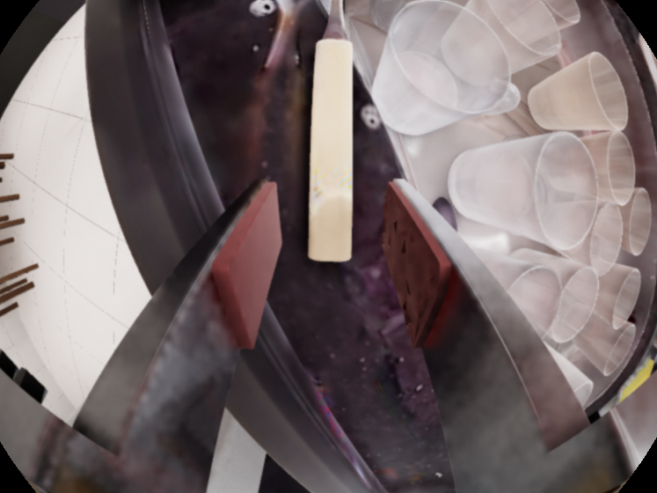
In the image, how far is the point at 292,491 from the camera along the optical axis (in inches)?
29.92

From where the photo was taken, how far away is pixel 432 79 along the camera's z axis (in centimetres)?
16.4

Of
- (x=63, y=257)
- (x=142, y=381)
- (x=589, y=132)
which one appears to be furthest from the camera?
(x=63, y=257)

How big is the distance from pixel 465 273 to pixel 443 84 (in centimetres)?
19.8

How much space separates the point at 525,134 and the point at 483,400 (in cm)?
29.4

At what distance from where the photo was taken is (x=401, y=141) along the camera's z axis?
0.21 meters

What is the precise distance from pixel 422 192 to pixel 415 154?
0.03 metres

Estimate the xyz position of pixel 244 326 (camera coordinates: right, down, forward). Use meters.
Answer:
(-0.015, 0.015, 0.045)

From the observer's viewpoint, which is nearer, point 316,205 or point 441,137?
point 316,205

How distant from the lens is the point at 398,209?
0.06 metres

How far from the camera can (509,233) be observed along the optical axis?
8.96 inches

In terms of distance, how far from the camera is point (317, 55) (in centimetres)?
8.5

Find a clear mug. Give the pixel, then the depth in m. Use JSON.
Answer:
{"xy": [450, 84], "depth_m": 0.165}

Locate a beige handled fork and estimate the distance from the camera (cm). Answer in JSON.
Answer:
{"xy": [337, 223], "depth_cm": 9.9}

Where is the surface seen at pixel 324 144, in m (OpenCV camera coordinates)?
(-0.001, -0.038, 0.092)

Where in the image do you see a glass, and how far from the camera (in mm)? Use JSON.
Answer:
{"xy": [535, 185], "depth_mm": 104}

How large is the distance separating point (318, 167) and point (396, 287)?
5.4 cm

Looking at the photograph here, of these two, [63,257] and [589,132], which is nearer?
[589,132]

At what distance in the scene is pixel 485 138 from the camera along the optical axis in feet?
0.68

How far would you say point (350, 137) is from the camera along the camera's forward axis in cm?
9.2
